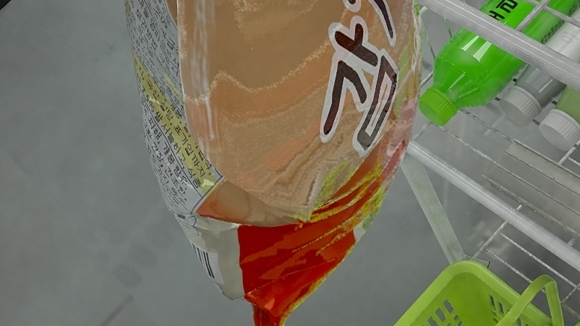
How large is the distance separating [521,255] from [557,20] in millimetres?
423

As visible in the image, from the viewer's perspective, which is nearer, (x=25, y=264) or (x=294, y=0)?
(x=294, y=0)

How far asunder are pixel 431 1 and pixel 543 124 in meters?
0.244

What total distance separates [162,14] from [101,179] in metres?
1.239

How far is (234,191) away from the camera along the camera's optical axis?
234 millimetres

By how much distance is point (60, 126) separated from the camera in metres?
1.504

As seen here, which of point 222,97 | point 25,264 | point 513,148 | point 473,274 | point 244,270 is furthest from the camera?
point 25,264

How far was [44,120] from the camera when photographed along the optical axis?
4.999 feet

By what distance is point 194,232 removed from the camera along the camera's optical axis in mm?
274

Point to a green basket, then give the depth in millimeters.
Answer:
(465, 298), 966 millimeters

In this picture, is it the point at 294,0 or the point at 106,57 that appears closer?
the point at 294,0

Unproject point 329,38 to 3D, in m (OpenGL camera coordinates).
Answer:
(0.009, 0.028, -0.206)

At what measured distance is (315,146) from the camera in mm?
203

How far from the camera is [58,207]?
141.6 cm

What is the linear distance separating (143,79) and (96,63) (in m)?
1.340

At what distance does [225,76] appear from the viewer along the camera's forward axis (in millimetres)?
180

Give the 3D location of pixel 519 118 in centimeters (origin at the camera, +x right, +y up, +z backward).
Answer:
(18.7, 3.6, -75.2)

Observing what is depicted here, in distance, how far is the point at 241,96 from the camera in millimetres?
182
